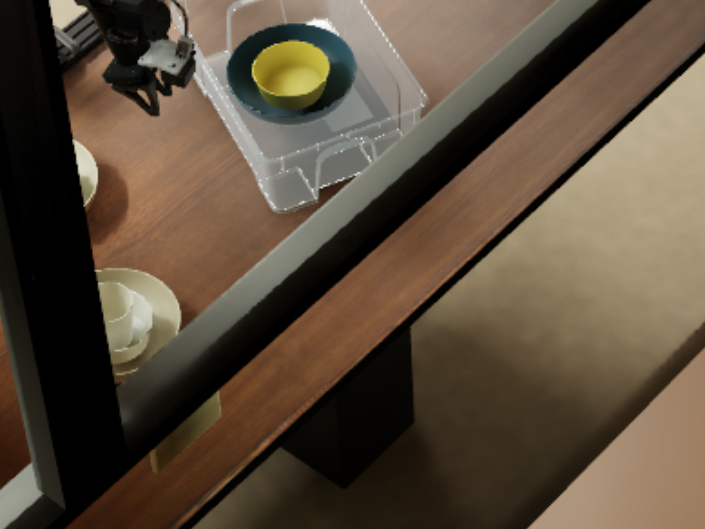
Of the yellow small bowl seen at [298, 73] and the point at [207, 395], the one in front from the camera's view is the point at [207, 395].
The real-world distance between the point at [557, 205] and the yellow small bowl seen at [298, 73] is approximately 0.95 m.
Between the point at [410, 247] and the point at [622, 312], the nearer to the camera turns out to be the point at [410, 247].
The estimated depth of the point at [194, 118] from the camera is 4.54 m.
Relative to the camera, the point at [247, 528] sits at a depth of 4.93 m.
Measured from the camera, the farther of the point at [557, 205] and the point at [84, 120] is the point at [557, 205].
